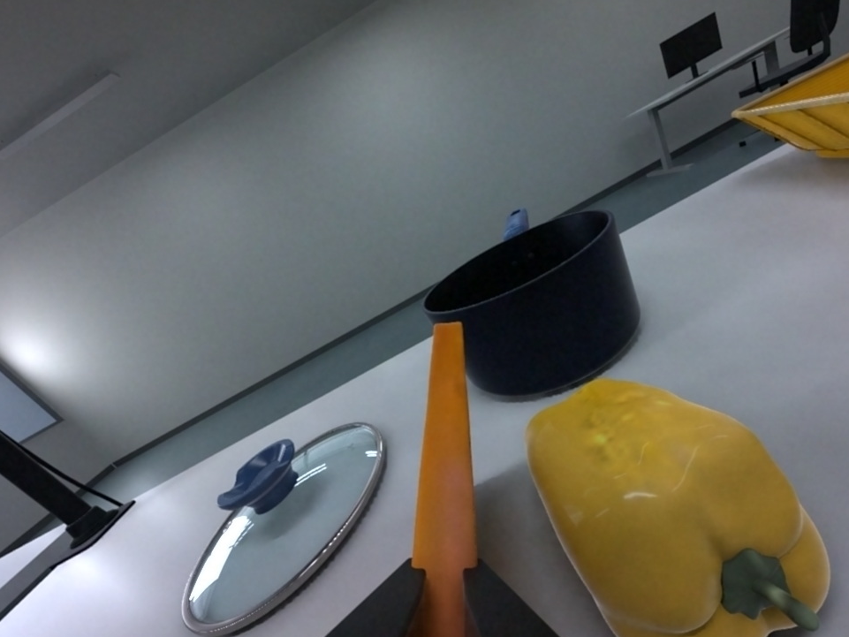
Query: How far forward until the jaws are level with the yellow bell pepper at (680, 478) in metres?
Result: 0.02
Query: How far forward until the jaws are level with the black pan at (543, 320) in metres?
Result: 0.13
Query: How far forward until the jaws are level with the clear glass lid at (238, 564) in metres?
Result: 0.17
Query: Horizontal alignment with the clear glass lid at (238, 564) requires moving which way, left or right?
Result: left
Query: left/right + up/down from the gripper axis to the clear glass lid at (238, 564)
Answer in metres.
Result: 0.14 left, 0.09 down
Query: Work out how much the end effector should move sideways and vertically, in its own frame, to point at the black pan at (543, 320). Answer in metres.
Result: 0.06 right, 0.07 up
